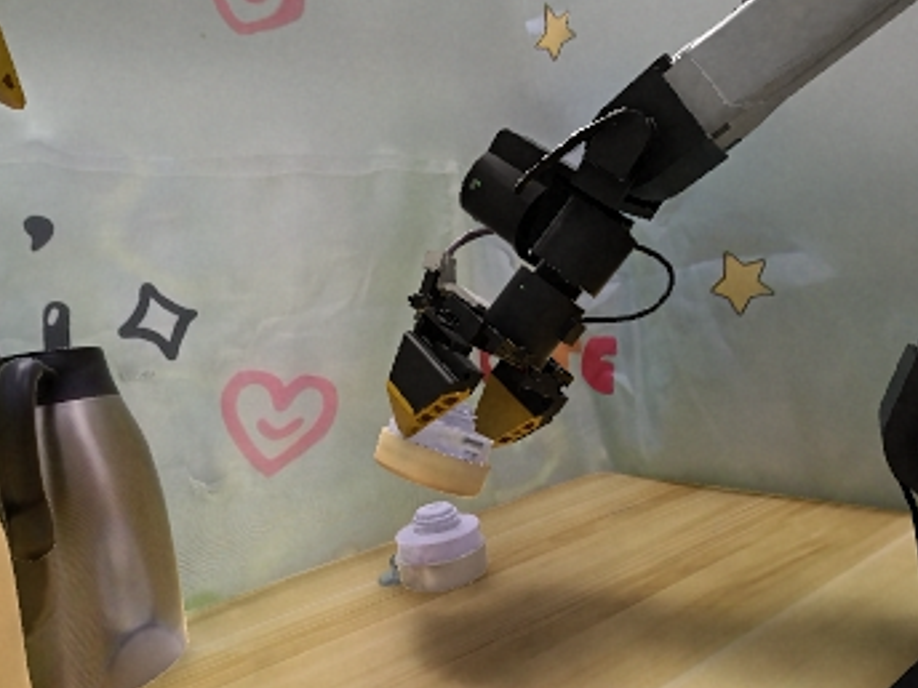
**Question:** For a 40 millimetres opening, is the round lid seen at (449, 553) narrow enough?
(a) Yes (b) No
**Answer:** b

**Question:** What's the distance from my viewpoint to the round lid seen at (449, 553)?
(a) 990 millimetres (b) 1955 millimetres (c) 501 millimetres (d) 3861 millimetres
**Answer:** c

